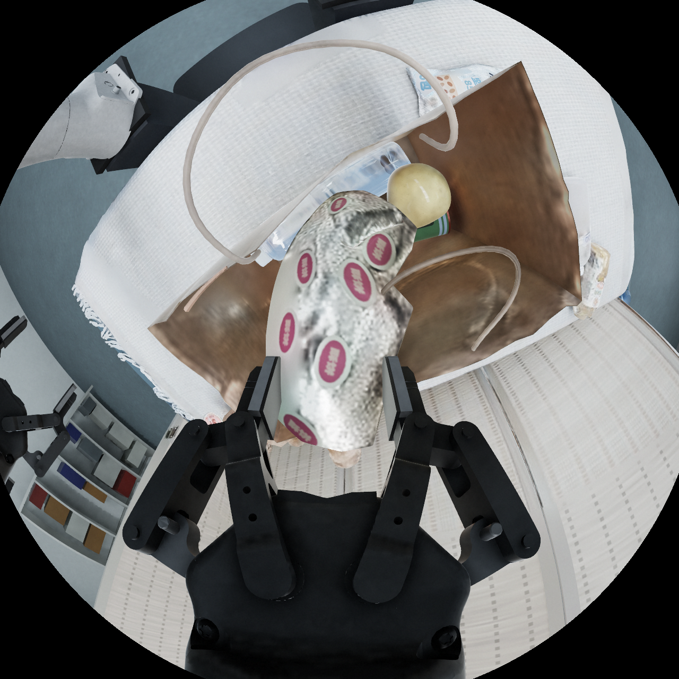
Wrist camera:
### Can you tell how far point <337, 88> is from the camera?
a) 0.229 m
b) 0.145 m
a)

### the depth at the brown paper bag at <520, 227>?
a) 0.100 m
b) 0.233 m
c) 0.355 m
d) 0.152 m
d)

### camera distance: point <482, 99> less than point <93, 292>?
a) Yes
b) No
a)

